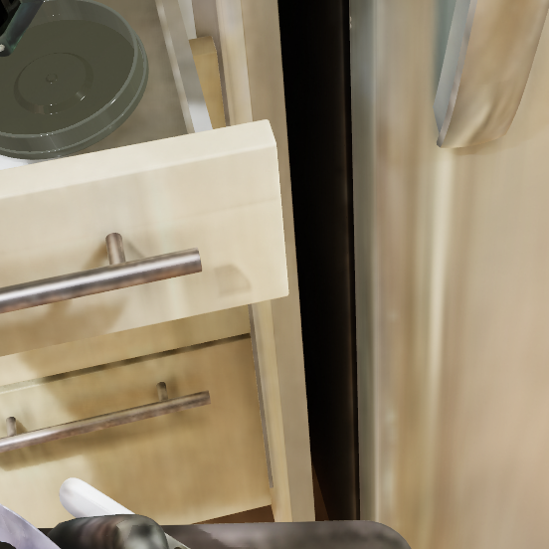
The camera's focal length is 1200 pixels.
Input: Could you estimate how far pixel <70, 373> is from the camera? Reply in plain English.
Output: From the look of it, pixel <70, 373> is 1.005 m from the camera.
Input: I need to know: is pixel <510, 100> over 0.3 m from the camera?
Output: Yes.
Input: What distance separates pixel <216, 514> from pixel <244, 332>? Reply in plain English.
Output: distance from pixel <216, 514> to pixel <244, 332> is roughly 0.280 m
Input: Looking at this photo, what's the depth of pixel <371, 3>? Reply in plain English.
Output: The estimated depth of pixel <371, 3> from the camera is 0.579 m.
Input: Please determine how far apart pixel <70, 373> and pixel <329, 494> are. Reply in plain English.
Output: The distance of pixel <70, 373> from pixel <329, 494> is about 0.359 m.
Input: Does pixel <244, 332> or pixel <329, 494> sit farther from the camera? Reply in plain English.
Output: Of pixel <244, 332> and pixel <329, 494>, the more remote from the camera is pixel <329, 494>.
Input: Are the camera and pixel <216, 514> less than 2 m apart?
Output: Yes.
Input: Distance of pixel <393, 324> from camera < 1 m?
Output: Yes.
